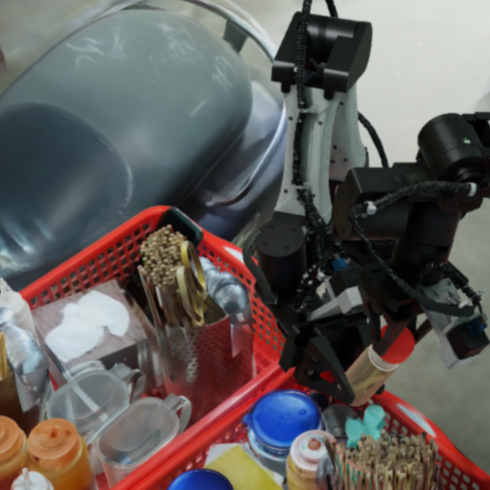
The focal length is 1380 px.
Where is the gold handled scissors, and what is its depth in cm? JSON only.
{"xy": [202, 301], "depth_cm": 167.8}
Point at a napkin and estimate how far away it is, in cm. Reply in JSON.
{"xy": [72, 344], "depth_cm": 173.6}
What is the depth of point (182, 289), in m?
1.585
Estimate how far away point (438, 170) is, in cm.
132.5
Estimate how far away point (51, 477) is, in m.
1.560
